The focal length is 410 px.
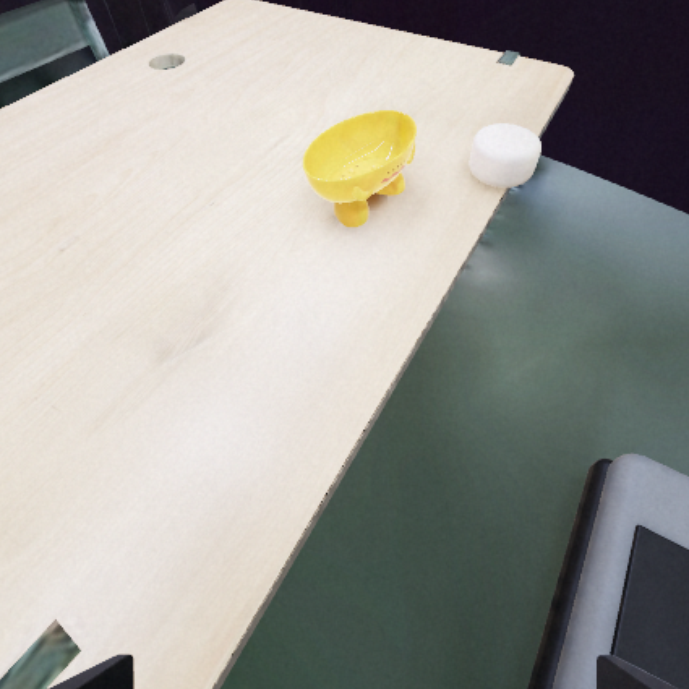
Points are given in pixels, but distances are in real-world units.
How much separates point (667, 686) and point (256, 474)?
0.225 m

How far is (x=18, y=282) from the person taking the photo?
365mm

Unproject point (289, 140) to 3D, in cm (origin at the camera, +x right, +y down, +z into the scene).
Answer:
(-5.8, -23.6, 46.6)

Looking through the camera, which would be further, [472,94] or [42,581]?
[472,94]

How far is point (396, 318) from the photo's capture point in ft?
1.051

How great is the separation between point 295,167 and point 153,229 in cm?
15.6

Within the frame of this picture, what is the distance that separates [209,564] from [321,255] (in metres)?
0.245

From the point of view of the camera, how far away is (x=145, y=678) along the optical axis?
0.691ft

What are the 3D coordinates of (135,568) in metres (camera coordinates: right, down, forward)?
(-0.113, 0.121, 0.238)

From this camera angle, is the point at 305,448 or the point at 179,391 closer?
the point at 305,448

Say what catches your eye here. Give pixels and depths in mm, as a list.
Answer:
- yellow soap dish (355,159): 399 mm
- white rounded disc (514,166): 375 mm

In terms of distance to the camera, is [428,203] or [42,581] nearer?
[42,581]

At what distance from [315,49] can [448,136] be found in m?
0.288

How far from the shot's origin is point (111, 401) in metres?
0.297

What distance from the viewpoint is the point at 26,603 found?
0.233 m

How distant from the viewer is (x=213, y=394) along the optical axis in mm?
294

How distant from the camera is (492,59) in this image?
55.8cm

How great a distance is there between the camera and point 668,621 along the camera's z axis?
1.799 ft
